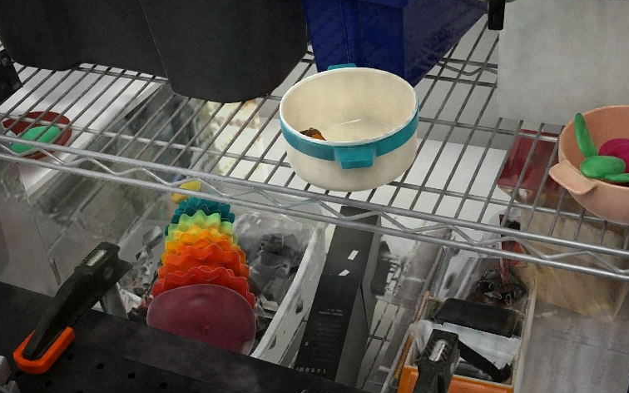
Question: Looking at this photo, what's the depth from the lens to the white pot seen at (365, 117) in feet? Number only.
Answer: 3.1

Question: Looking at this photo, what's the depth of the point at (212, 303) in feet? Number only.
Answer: 4.2

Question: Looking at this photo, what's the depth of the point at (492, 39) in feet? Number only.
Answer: 6.5

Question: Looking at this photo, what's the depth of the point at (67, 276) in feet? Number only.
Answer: 4.8

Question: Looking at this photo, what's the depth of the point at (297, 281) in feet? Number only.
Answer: 4.7

